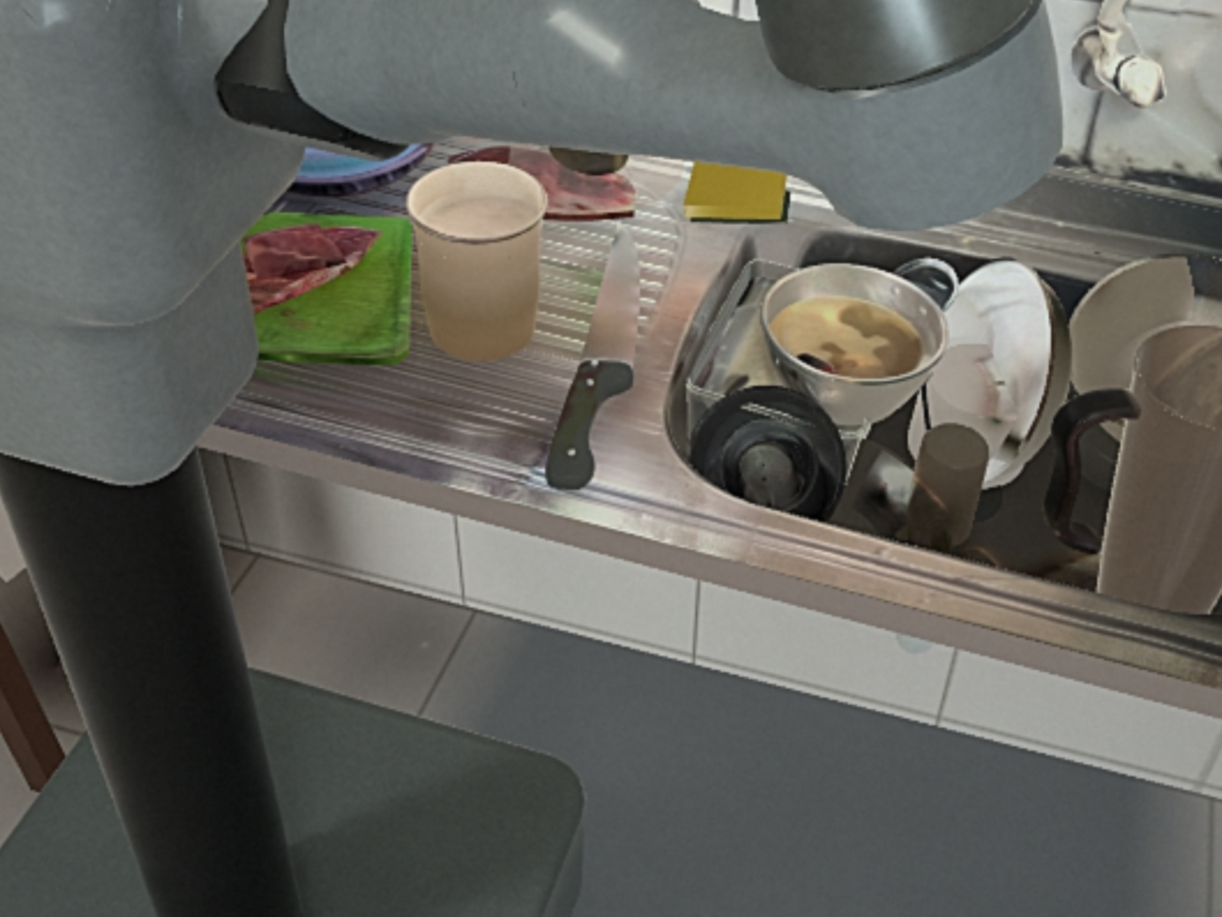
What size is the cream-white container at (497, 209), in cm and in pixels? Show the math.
Physical size ≈ 16.3 cm
Edges: (477, 162), (477, 360)
Size in pixels = 360 − 162 = 198 px
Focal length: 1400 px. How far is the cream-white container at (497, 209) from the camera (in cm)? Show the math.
Depth = focal length × physical size / size in pixels = 1400 × 16.3 / 198 = 115.3 cm
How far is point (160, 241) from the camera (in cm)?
71.2
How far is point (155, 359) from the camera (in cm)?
81.5
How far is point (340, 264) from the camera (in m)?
1.208
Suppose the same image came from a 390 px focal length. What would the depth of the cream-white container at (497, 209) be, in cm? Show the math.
Depth = focal length × physical size / size in pixels = 390 × 16.3 / 198 = 32.1 cm
